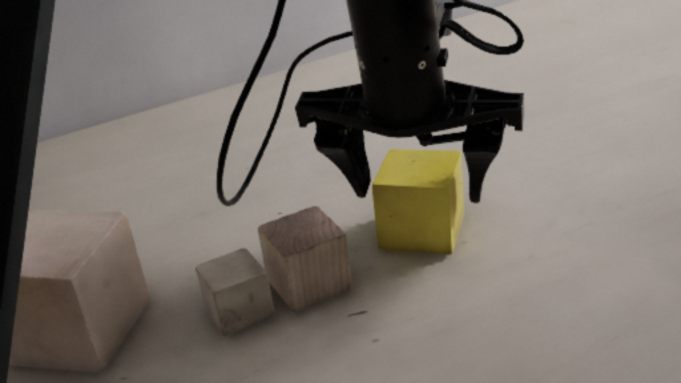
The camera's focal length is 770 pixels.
Can you estimate how far the spot at (161, 266) is from the smallest light wooden cube seen at (234, 281) in centimetres?
Answer:
12.2cm
Which is the closer of the two, the spot at (165, 270) or the smallest light wooden cube seen at (234, 281)?
Answer:
the smallest light wooden cube seen at (234, 281)
how far apart the yellow cube seen at (422, 188) and the spot at (261, 259)
(Unit: centimetres)
Answer:
14.5cm
How far away from the viewer does the yellow cube seen at (422, 188) sit in centimetres?
Answer:
57.7cm
Depth of the grey brown wooden cube seen at (323, 270) from the viewer in centimetres?
Answer:
55.6cm
the depth at the spot at (471, 186) in centimetres?
Answer:
57.8cm
